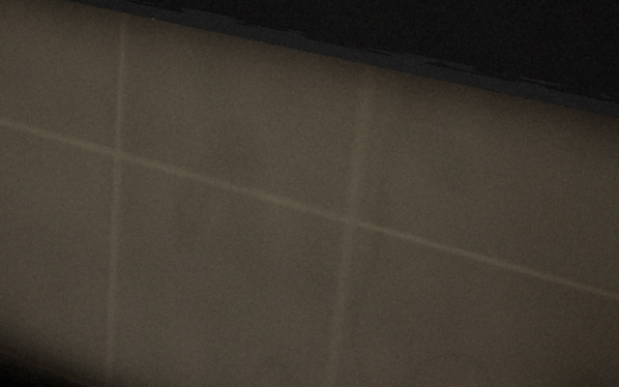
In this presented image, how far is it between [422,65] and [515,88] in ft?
0.326

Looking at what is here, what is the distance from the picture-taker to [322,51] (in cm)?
108.7

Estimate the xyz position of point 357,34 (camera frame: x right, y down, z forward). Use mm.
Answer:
(50, -165, 1063)

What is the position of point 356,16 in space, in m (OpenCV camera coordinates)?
(0.048, -0.182, 1.059)

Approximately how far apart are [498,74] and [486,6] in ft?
0.218

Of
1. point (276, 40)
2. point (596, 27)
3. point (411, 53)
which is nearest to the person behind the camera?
point (596, 27)

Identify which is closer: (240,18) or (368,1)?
(368,1)

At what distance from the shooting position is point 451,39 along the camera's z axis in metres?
1.017

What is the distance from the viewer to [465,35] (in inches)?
39.71

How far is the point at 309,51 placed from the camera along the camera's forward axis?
109.5cm

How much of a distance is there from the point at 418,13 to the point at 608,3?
187mm

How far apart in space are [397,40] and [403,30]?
1.2 cm

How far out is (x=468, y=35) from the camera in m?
1.007

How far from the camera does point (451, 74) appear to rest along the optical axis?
102.6 cm

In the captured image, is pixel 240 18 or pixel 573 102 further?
pixel 240 18

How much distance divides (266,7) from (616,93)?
0.380 meters

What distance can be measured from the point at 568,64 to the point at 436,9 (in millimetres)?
141

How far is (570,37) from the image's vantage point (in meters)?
0.961

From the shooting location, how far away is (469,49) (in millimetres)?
1011

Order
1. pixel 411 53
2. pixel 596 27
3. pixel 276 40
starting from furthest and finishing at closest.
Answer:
pixel 276 40, pixel 411 53, pixel 596 27

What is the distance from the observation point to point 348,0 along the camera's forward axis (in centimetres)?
105.8

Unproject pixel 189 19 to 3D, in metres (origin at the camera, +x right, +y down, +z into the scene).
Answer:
(-0.136, -0.196, 1.157)

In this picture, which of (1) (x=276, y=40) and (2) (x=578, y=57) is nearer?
(2) (x=578, y=57)
